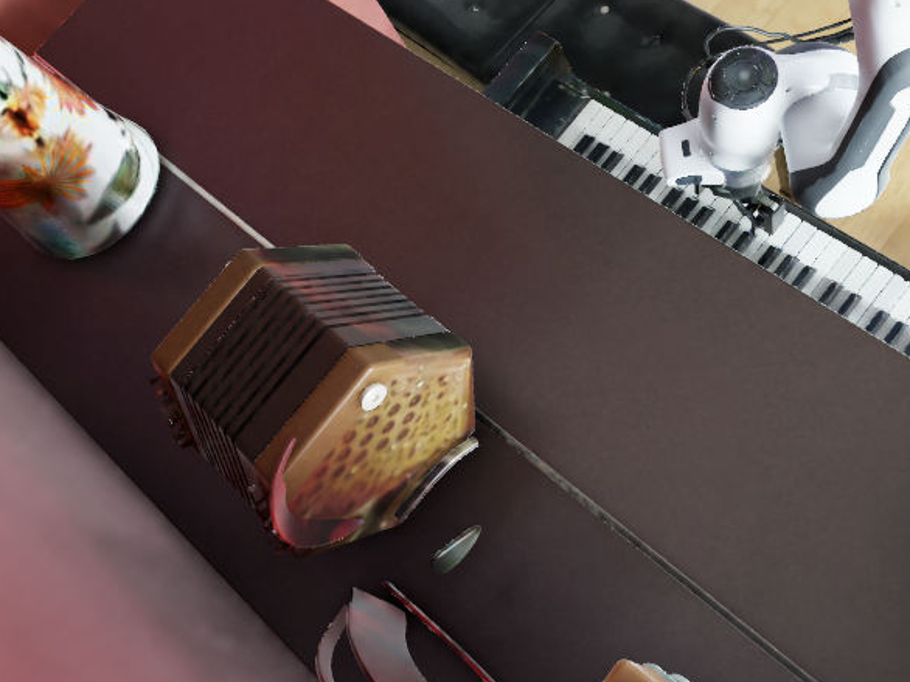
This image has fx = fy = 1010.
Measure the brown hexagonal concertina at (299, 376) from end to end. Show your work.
Actual size: about 19.5 cm
Edges: (208, 287), (422, 497)
Size in the image = sqrt((422 - 208)^2 + (497 - 287)^2) = 300 px
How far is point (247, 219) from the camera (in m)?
0.86
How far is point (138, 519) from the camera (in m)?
0.75
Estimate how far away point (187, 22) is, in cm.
96.2
